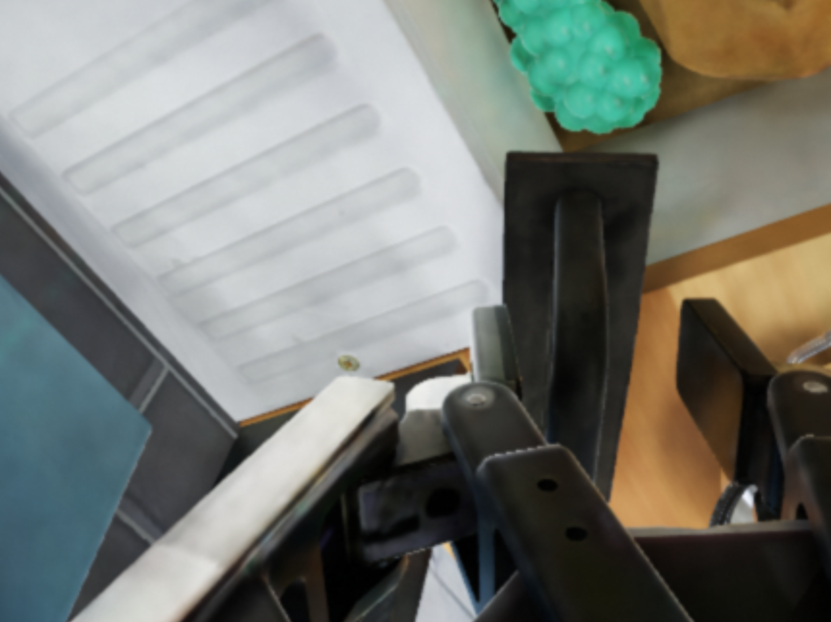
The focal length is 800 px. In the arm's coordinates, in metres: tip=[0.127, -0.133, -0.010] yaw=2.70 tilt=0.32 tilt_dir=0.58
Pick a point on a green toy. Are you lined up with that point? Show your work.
Green toy: at (557, 20)
Where the gripper would land: (593, 252)
Error right in the picture ≈ -0.014 m
Error up in the picture ≈ 0.030 m
Picture right, in the arm's axes = (cos(yaw), sin(yaw)) = (cos(2.70), sin(2.70)) = (-0.904, 0.427)
Picture up, in the arm's axes = (-sin(yaw), cos(yaw)) = (-0.427, -0.904)
Move = error right × picture right + error up × picture up = -0.014 × (-0.904, 0.427) + 0.030 × (-0.427, -0.904) = (0.000, -0.033) m
New position = tip + move = (0.127, -0.133) + (0.000, -0.033) = (0.127, -0.166) m
Distance to move = √(0.000² + (-0.033)²) = 0.033 m
Lined up (within 0.02 m)? 0.033 ≥ 0.02, so no
